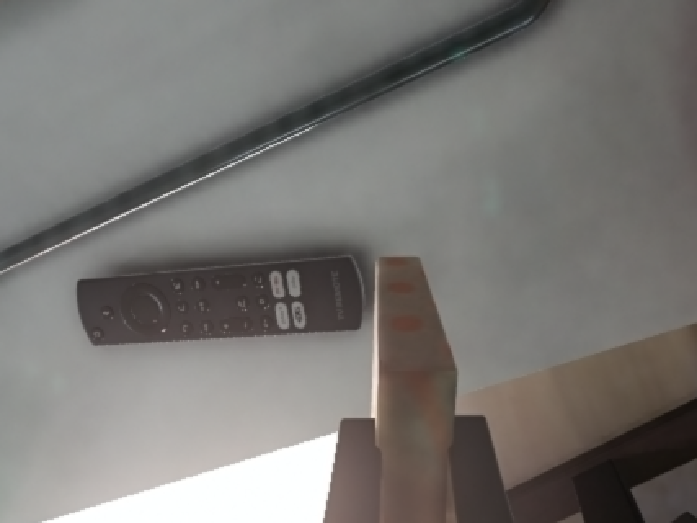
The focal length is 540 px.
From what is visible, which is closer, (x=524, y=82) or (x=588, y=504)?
(x=524, y=82)

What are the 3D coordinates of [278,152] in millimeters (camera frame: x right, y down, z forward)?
(-35, -55, 275)

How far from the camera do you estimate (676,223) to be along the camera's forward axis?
0.772 feet

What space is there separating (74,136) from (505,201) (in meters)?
0.23

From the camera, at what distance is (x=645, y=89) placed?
227 mm

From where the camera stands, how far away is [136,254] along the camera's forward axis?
1.008 feet

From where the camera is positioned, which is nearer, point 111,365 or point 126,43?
point 126,43

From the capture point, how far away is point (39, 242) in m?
0.31

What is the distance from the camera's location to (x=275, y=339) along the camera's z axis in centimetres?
29.8

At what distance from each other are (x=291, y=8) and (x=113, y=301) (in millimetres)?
176

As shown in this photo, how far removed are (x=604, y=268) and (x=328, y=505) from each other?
21.9cm

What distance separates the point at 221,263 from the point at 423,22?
0.16m

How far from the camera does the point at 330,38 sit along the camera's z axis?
25.6 centimetres

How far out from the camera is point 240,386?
310 millimetres

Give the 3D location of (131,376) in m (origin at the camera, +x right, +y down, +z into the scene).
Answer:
(-0.126, 0.067, 0.327)

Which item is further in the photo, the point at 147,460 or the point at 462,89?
the point at 147,460

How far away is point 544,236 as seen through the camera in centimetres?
25.1
